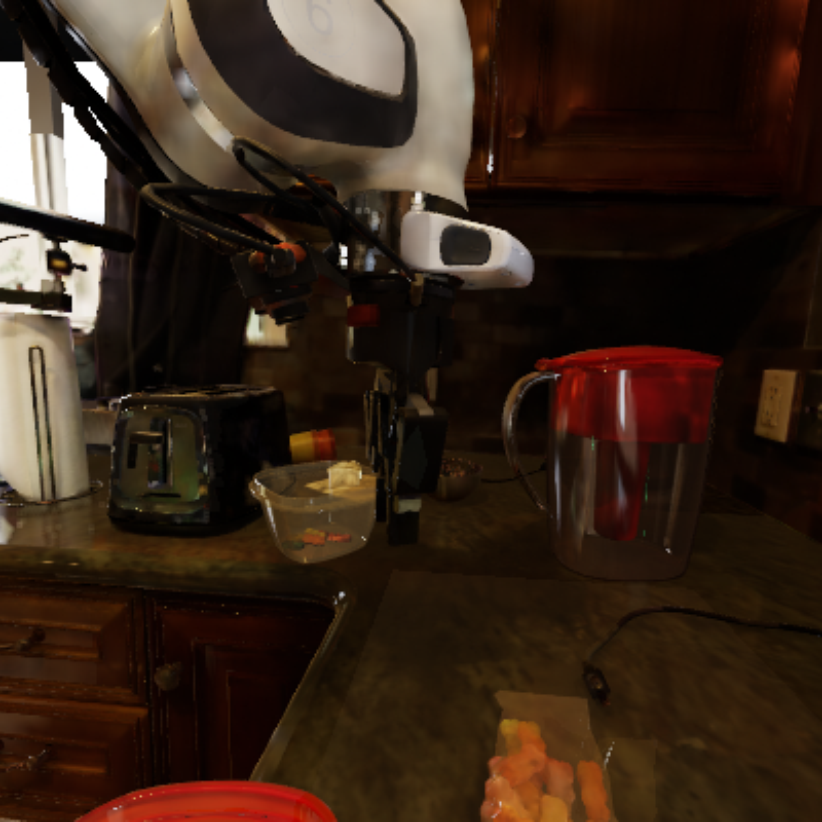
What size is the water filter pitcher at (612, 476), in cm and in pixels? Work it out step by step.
True size: about 24.5 cm
Endpoints: (612, 365), (612, 581)
Size in pixels = 581 - 365 = 216 px
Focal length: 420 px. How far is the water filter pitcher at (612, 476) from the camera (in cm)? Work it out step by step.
Distance = focal length * true size / size in pixels = 420 * 24.5 / 216 = 47.6 cm
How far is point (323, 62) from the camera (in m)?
0.188
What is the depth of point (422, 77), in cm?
23.8
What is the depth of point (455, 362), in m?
1.071
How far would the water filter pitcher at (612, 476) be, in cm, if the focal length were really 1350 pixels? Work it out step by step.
Distance = focal length * true size / size in pixels = 1350 * 24.5 / 216 = 153.1 cm
